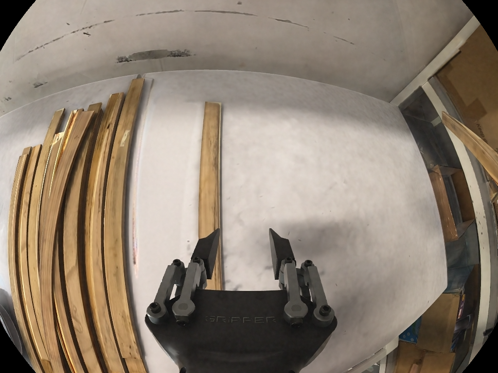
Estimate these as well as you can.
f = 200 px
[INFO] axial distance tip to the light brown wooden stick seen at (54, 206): 0.007 m
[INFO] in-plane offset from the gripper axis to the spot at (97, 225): left by 0.218 m, down by 0.024 m
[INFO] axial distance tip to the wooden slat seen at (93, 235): 0.020 m
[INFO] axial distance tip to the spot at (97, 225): 0.030 m
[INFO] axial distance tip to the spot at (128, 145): 0.113 m
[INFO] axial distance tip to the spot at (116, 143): 0.111 m
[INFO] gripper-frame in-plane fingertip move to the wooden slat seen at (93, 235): left by 0.223 m, down by 0.035 m
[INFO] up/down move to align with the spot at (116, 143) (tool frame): up by 0.089 m
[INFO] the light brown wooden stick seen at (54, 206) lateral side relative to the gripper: left
